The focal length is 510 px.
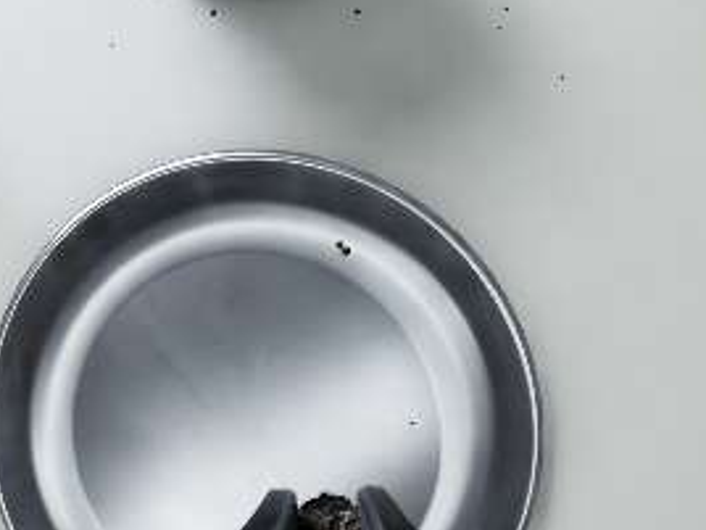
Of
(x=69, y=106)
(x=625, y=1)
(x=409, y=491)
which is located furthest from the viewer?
(x=625, y=1)

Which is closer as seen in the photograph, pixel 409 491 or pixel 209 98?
pixel 409 491

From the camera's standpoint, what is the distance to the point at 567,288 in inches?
7.21

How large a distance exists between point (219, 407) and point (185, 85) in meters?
0.126

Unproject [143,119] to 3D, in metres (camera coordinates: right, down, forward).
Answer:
(-0.082, -0.059, 0.186)

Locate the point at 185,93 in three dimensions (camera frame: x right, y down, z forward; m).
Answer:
(-0.065, -0.070, 0.189)

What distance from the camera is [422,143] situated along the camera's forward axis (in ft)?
0.622

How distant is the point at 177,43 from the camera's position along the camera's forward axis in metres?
0.193

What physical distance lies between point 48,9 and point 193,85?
3.83 inches

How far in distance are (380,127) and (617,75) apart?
0.116 metres

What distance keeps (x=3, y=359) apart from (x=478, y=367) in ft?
0.560

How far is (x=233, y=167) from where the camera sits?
0.167 metres

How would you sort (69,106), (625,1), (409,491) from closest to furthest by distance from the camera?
(409,491) → (69,106) → (625,1)

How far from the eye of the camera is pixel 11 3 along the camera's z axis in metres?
0.195

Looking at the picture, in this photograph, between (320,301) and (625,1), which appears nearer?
(320,301)

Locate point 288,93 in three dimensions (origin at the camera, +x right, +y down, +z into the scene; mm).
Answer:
(-24, -67, 190)

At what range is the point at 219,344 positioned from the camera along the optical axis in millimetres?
171

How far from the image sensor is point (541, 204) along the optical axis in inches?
7.40

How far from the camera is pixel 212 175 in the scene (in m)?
0.168

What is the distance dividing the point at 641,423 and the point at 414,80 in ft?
0.536

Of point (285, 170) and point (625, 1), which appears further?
point (625, 1)

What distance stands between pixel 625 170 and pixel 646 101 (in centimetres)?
4.0

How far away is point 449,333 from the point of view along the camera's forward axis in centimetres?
17.3
